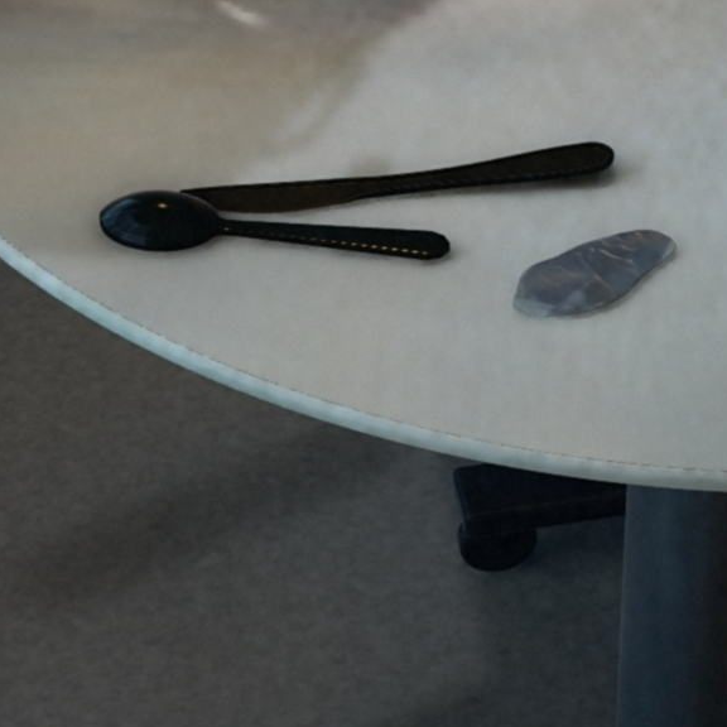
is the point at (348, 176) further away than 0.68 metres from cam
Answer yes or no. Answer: Yes
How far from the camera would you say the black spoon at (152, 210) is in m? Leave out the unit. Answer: 1.080
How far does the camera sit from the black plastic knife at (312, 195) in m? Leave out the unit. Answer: 1.101
